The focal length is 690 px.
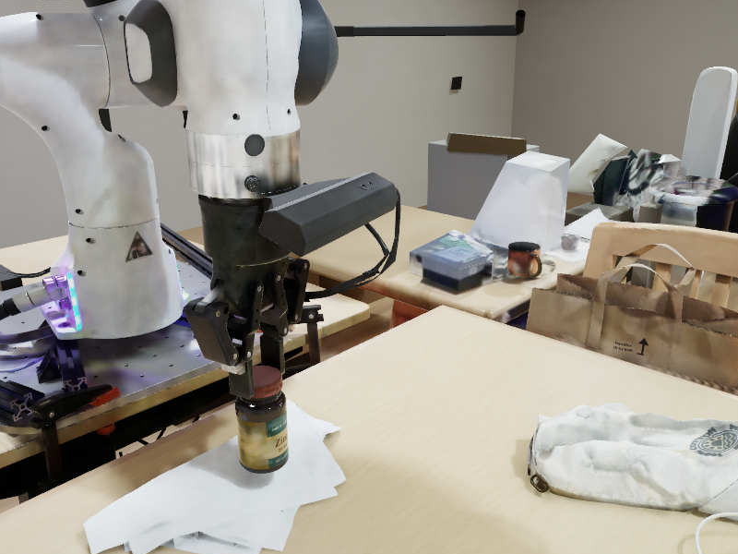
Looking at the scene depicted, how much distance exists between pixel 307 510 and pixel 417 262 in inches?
60.74

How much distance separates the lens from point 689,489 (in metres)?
0.623

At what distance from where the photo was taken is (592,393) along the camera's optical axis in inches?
32.85

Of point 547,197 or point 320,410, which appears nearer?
point 320,410

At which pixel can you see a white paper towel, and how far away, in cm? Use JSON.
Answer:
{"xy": [208, 502], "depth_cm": 63.2}

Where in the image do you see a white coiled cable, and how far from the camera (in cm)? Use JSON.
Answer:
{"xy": [734, 514], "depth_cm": 58.5}

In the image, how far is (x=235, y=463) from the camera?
67.5 centimetres

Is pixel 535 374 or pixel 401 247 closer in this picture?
pixel 535 374

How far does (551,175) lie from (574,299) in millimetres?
1358

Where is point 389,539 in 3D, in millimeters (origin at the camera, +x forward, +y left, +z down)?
(604, -18, 228)

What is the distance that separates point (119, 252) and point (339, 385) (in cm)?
31.9

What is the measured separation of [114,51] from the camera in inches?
31.50

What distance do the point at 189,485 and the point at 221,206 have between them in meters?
0.279

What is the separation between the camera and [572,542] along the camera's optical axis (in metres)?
0.596

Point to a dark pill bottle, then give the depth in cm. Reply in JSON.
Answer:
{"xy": [254, 418], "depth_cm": 61.2}

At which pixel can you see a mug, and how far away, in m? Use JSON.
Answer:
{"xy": [523, 265], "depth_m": 2.120}

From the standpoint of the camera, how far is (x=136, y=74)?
561 millimetres

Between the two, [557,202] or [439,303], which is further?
[557,202]

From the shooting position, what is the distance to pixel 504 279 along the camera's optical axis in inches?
83.78

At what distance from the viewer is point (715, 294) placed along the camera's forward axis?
3.631ft

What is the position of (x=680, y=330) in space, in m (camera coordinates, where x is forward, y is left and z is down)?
(0.894, -0.405, 0.069)
